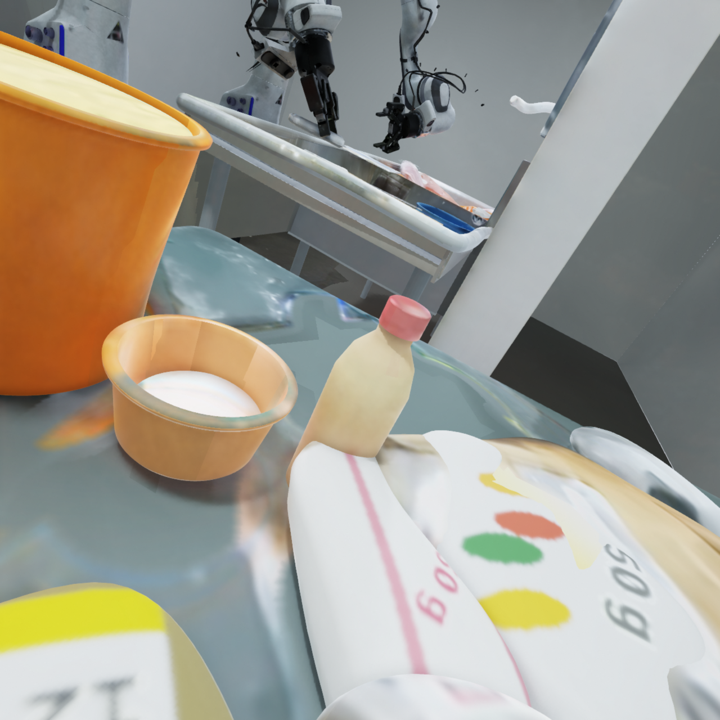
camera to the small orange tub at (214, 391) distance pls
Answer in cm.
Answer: 33.0 centimeters
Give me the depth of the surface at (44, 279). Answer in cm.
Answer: 24.6 centimeters
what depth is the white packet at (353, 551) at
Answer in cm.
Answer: 22.1 centimeters
